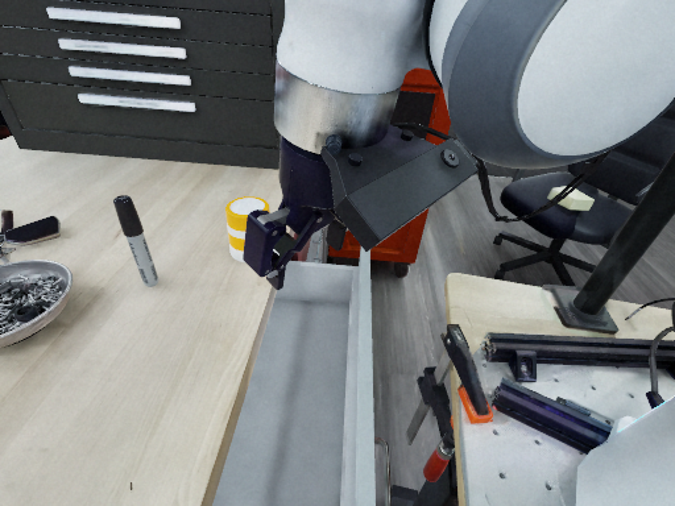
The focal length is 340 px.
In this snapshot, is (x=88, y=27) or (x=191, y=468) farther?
(x=88, y=27)

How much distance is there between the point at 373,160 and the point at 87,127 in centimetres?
88.1

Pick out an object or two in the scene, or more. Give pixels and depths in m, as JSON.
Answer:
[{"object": "dark grey tool chest", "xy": [106, 111], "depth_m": 0.793}, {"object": "grey metal bowl", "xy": [12, 273], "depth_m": 0.460}, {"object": "grey pen", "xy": [150, 274], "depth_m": 0.481}]

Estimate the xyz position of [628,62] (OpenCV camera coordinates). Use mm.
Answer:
(99, -65, 117)

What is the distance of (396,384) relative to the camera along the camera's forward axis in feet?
4.468

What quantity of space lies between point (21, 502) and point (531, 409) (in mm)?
460

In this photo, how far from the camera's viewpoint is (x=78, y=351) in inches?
15.86

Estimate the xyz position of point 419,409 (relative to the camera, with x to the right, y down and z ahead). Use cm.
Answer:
(12.1, 23.0, 50.6)

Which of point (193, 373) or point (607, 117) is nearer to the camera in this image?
point (607, 117)

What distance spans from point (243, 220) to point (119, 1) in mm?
548

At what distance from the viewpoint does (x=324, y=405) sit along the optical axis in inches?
21.00

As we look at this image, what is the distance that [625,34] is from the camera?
0.113 m

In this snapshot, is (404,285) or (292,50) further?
(404,285)

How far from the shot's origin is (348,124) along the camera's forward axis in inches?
8.78

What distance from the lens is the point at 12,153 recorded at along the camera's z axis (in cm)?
83.5

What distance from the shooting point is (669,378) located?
41.0cm

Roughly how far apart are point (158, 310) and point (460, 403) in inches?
15.48

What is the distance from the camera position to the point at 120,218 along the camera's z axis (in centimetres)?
42.2
